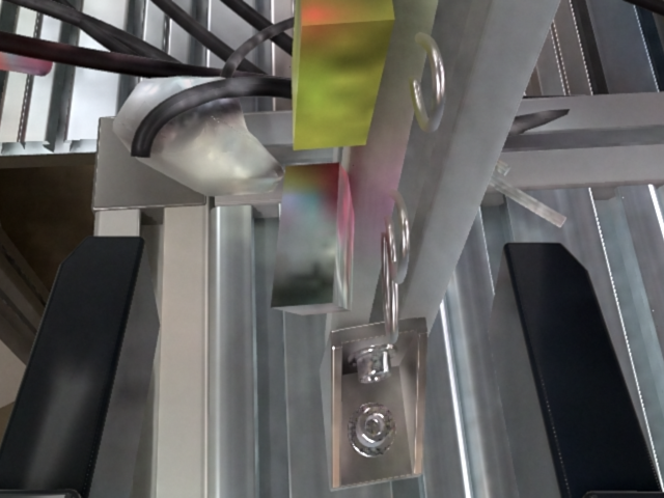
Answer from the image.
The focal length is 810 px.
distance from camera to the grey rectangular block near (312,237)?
13.6 centimeters

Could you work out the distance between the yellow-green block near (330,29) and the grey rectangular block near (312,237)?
4.4 centimeters

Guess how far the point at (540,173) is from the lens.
28.9 centimeters

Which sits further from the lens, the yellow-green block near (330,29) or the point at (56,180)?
the point at (56,180)

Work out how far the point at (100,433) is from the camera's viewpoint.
7.6 centimeters

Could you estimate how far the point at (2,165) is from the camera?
36.0 centimeters

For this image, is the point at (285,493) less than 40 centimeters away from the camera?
yes

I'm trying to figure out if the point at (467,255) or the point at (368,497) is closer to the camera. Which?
the point at (368,497)

